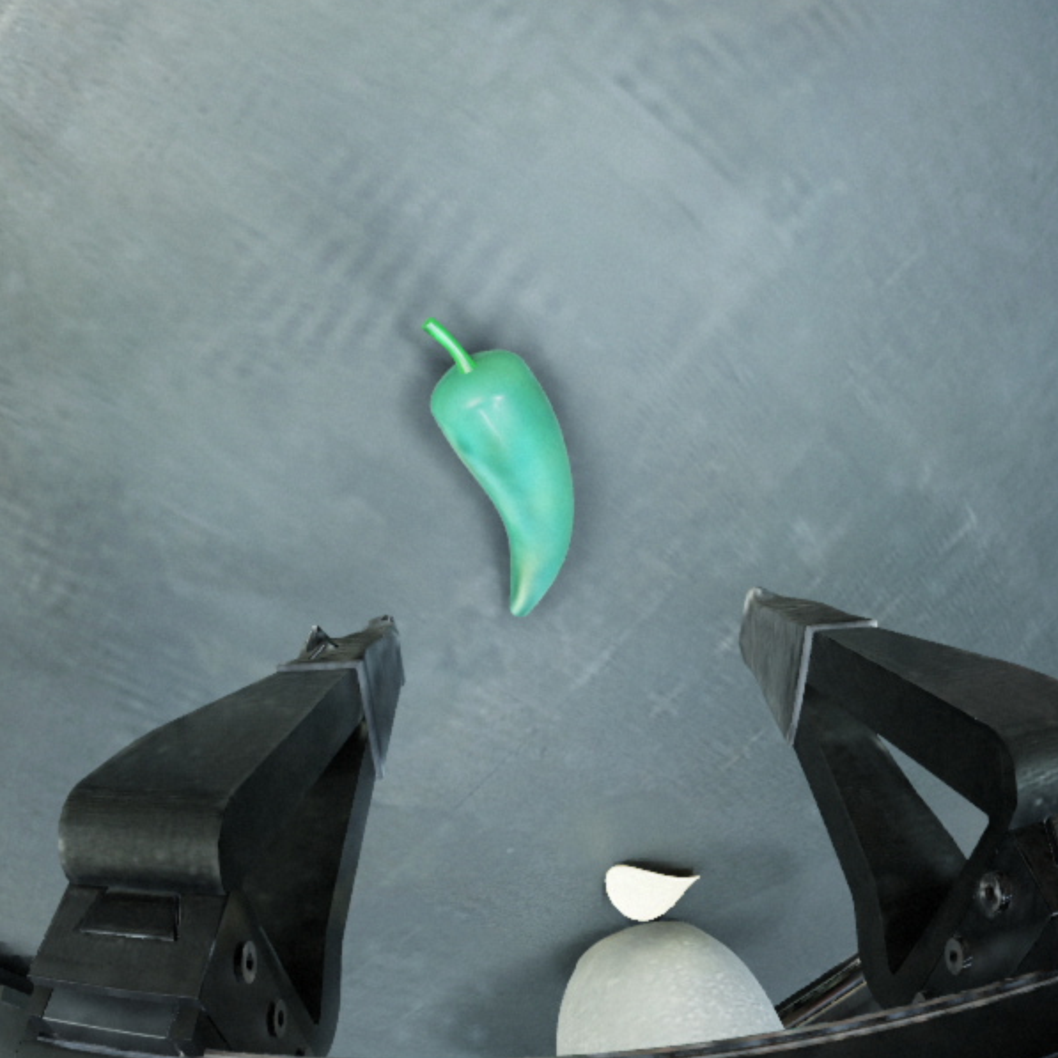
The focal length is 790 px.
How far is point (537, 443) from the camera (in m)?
0.202
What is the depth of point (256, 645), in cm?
25.8
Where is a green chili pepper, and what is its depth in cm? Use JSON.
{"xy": [525, 479], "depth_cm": 20.8}
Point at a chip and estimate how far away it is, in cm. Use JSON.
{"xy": [642, 904], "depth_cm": 35.7}
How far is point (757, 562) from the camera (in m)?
0.266
